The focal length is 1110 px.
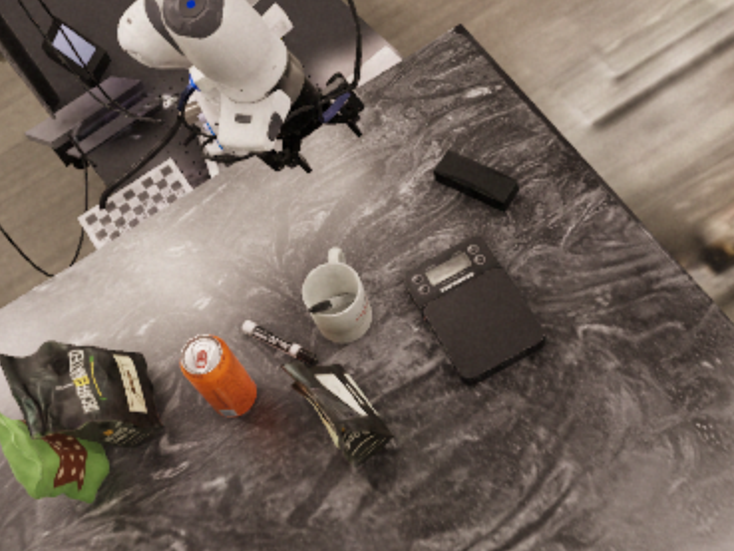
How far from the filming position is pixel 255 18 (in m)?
1.147

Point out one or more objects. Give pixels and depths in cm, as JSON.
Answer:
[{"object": "black oblong block", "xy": [500, 193], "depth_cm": 158.9}, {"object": "green bag", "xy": [40, 470], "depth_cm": 134.6}, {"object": "digital scale", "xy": [494, 309], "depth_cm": 151.1}, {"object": "small black pouch", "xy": [331, 396], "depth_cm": 138.5}, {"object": "large black bag", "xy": [54, 392], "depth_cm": 144.2}, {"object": "orange drink can", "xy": [227, 392], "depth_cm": 145.9}]

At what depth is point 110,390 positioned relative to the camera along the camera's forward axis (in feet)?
4.838

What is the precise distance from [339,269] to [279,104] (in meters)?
0.355

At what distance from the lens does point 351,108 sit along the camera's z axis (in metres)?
1.359

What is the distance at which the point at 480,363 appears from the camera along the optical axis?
1481 millimetres

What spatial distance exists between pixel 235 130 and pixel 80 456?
1.725 ft

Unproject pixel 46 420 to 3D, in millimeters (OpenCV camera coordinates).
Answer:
(-405, 183, 1407)

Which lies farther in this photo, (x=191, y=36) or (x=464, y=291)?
(x=464, y=291)

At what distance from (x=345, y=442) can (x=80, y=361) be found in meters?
0.368

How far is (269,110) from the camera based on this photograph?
1212 millimetres

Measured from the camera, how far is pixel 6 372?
4.666ft

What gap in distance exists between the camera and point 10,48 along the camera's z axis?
1921mm

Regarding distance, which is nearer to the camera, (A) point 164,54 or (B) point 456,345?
(B) point 456,345

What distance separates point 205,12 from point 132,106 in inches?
40.89

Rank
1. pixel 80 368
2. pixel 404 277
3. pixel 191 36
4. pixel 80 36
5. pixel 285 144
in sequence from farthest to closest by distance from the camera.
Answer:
1. pixel 80 36
2. pixel 404 277
3. pixel 80 368
4. pixel 285 144
5. pixel 191 36

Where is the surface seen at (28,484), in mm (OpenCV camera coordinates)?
(-414, 255, 1366)

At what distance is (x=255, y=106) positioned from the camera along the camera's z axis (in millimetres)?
1218
